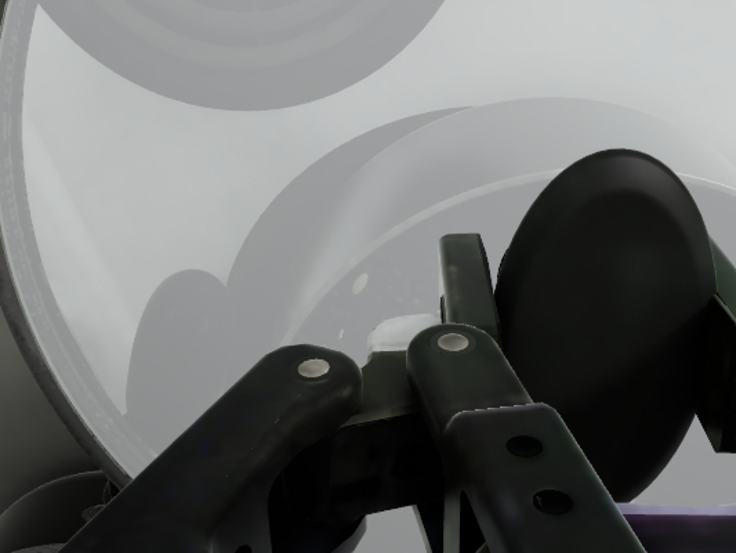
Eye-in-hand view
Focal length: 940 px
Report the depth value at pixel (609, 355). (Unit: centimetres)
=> 14.5
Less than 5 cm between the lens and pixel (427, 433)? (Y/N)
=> N.
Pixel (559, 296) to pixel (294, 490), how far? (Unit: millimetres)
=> 49
